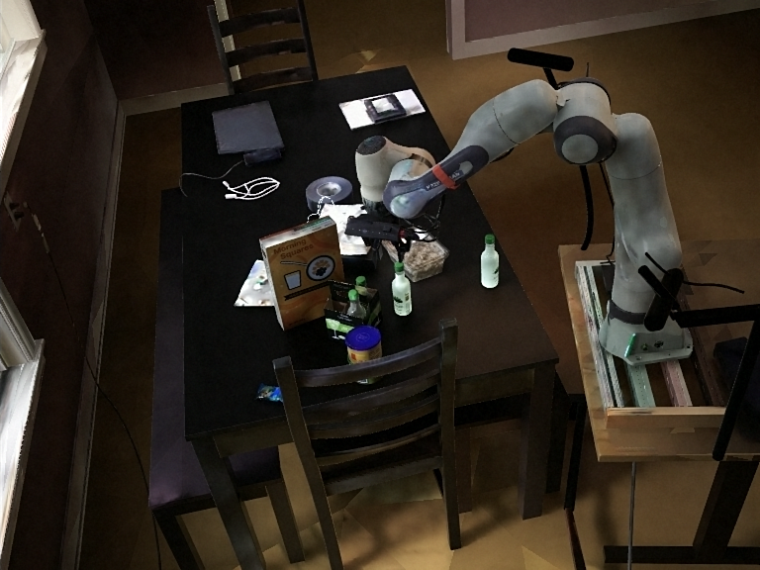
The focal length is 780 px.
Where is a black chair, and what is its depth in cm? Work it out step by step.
Position in the image: (367, 451)
Edges: (303, 469), (454, 433)
Size in pixels = √((454 − 303)² + (469 − 433)²) = 155 px
Physical size ≈ 40.5 cm
Depth = focal length × physical size / size in pixels = 780 × 40.5 / 155 = 203.8 cm
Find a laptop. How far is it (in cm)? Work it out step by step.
Position in the image: (237, 122)
Edges: (215, 134), (276, 125)
Size in pixels = √((276 − 215)² + (134 − 125)²) = 62 px
Physical size ≈ 23.3 cm
Depth = focal length × physical size / size in pixels = 780 × 23.3 / 62 = 293.1 cm
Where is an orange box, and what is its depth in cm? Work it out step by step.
Position in the image: (304, 278)
Edges: (269, 282), (342, 263)
Size in pixels = √((342 − 269)² + (282 − 263)²) = 75 px
Physical size ≈ 20.1 cm
Depth = focal length × physical size / size in pixels = 780 × 20.1 / 75 = 209.0 cm
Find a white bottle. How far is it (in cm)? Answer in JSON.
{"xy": [488, 274], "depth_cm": 216.6}
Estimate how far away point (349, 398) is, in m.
1.805
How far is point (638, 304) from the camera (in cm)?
181.1
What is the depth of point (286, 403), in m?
1.753
